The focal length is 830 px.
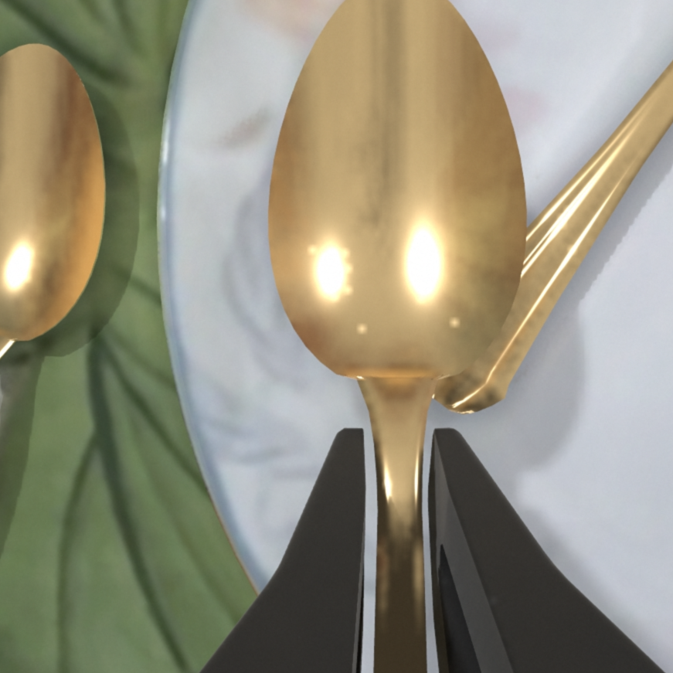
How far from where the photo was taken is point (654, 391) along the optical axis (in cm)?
16.3

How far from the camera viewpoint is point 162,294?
0.471 ft

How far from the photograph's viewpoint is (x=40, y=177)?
0.16 m

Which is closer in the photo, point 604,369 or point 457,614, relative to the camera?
point 457,614

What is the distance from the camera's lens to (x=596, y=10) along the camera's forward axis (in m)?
0.16

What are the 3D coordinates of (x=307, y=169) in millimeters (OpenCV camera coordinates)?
(-4, -23, 113)

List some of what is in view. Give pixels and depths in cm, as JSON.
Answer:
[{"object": "gold spoon", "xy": [379, 245], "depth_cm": 11.7}]

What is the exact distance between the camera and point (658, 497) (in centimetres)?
16.4

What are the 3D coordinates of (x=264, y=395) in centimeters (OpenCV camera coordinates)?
(-1.3, 1.1, 14.7)

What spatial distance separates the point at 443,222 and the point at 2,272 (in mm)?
91

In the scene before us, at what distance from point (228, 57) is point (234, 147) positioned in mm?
15

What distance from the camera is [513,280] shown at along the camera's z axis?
0.11 meters

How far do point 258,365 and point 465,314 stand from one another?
48mm

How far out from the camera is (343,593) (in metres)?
0.07

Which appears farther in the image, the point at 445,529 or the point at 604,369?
the point at 604,369

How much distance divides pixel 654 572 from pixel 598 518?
1.6 centimetres

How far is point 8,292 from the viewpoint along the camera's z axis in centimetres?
15.9

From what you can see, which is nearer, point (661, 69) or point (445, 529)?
point (445, 529)
